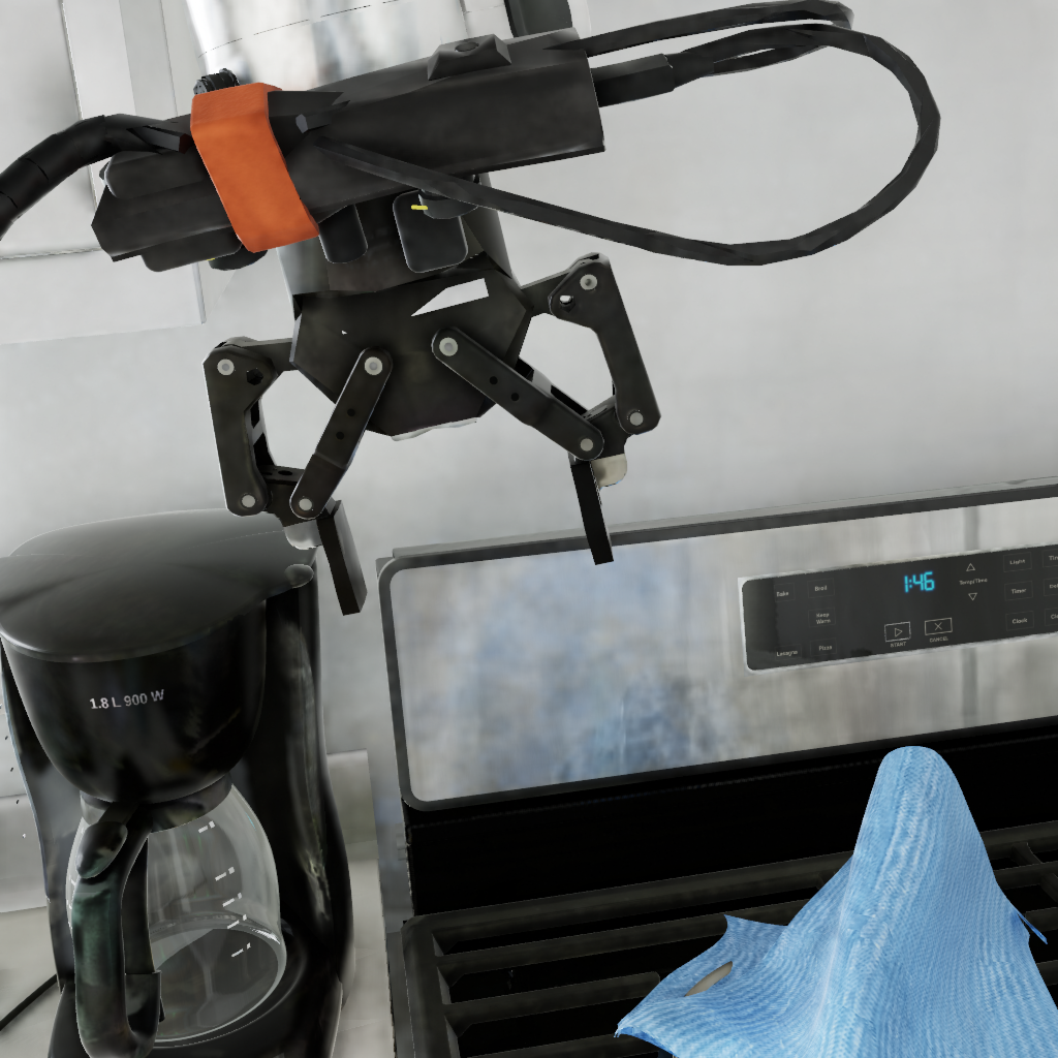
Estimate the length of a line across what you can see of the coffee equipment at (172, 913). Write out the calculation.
Actual size ≈ 14.7 cm
Edges: (159, 802), (187, 1038)
Apparent size = √((187 - 159)² + (1038 - 802)²) = 238 px
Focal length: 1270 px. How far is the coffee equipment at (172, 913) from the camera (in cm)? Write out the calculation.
Depth = focal length · actual size / apparent size = 1270 · 14.7 / 238 = 78.4 cm
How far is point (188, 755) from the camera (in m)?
0.714
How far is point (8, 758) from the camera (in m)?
0.980
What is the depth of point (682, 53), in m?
0.330
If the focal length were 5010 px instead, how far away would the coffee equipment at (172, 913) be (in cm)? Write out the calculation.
Depth = focal length · actual size / apparent size = 5010 · 14.7 / 238 = 309.4 cm
